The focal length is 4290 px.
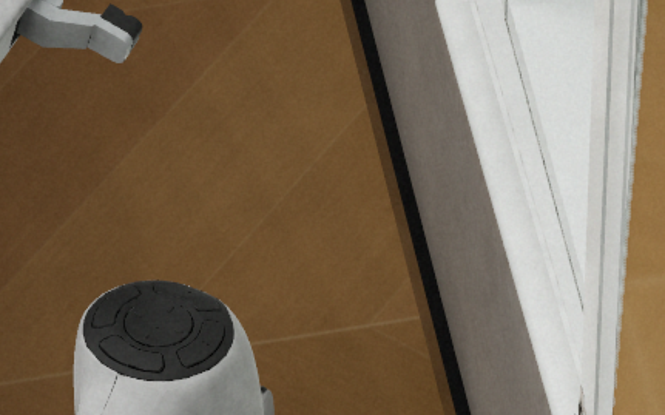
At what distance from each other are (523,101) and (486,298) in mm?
1093

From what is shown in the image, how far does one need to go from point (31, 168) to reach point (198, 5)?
23.4 centimetres

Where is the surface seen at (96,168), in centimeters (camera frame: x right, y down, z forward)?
(-20.3, -3.3, 368.5)

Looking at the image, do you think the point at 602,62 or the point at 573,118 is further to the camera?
the point at 573,118

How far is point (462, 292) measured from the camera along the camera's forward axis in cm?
336.2

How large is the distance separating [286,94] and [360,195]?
5.19 inches

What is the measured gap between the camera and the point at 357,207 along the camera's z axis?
11.976ft

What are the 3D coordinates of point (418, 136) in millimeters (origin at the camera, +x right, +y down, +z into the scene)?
(70, -58, 3484)

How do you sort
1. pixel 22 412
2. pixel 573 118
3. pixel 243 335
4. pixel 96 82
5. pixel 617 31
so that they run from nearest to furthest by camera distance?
pixel 617 31, pixel 243 335, pixel 573 118, pixel 22 412, pixel 96 82

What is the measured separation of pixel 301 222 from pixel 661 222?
6.255 ft

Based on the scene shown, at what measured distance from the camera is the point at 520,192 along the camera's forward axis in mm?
2107

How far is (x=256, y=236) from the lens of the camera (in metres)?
3.63

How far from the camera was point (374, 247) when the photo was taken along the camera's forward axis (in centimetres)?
362.2

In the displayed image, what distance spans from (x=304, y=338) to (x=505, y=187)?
1.45m

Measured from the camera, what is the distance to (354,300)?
3.59 meters

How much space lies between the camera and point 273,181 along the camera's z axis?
3671 millimetres

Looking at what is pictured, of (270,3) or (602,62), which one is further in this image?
(270,3)

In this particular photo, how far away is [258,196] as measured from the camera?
366.1 centimetres

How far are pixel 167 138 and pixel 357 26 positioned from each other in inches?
7.48

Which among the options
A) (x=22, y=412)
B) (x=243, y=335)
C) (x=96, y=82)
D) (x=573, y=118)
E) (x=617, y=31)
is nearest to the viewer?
(x=617, y=31)

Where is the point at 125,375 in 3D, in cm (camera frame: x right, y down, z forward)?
(-9.3, 7.6, 193.0)

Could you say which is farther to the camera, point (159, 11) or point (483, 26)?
point (159, 11)

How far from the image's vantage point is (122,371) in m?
1.93
